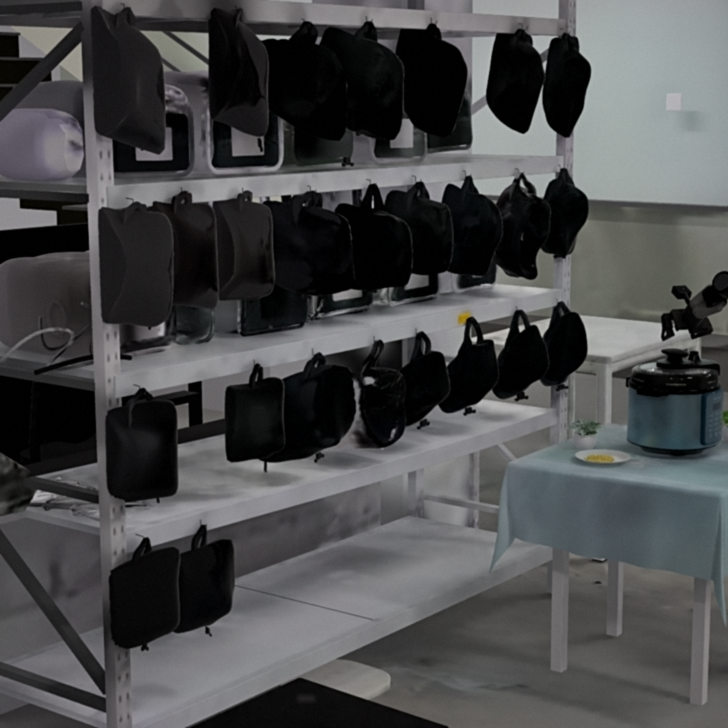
### Report the depth value at the surface at (x=332, y=218).
1: 20.6 feet
2: 12.8 feet
2

### Can you tell how far the black hanging accessory seen at (x=146, y=574) is from the camera?
1: 27.5 feet
2: 11.5 feet
3: 17.8 feet
4: 7.5 feet
2

### Along the viewing direction, how far away is the pressure cooker lid seen at (x=695, y=372)?
1: 14.1 feet
2: 52.9 feet
3: 34.0 feet
4: 21.9 feet
1

### The pressure cooker lid seen at (x=695, y=372) to the surface at (x=306, y=71), how far?
1: 4.6 feet
2: 2.1 feet
3: 3.1 feet
4: 1.4 feet
1

### At what distance from the camera does the surface at (x=215, y=204) appear?
1: 12.0 feet
2: 19.3 feet
1

